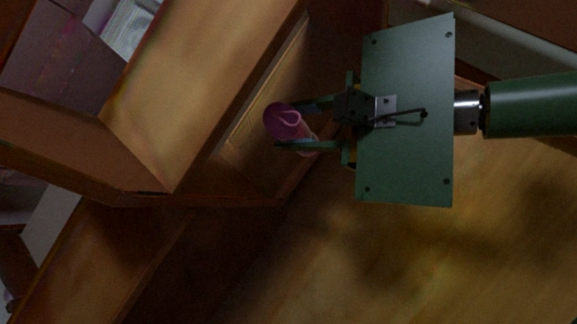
As for pixel <420, 165> and the purple bottle cap @ <278, 114>, the farther away is the purple bottle cap @ <278, 114>.
As for pixel <386, 44> and pixel <484, 119>, the farther away is pixel <386, 44>.
As for pixel <435, 21> and pixel <529, 119>, the farther away is pixel <435, 21>.
The distance from the camera to pixel <471, 128> is 0.208 meters.
Measured in 3D, the distance from pixel <471, 128> to the purple bottle cap @ <278, 114> is 0.155 meters.
